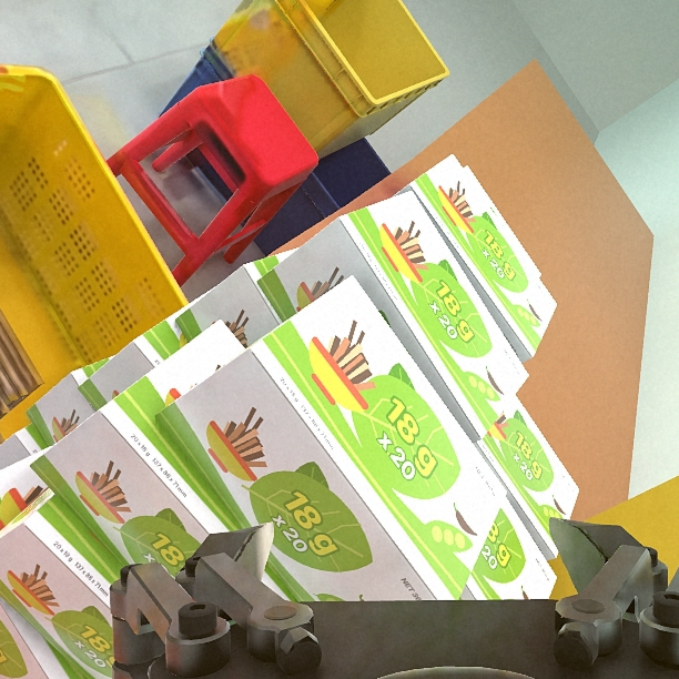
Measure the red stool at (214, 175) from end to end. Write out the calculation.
Real size ≈ 38.2 cm
Opposite edges: (156, 218), (291, 119)
Size in the image = √((291 − 156)² + (218 − 119)²) = 167 px
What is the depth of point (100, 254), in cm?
121.2
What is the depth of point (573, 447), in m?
1.450
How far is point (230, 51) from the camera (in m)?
1.684
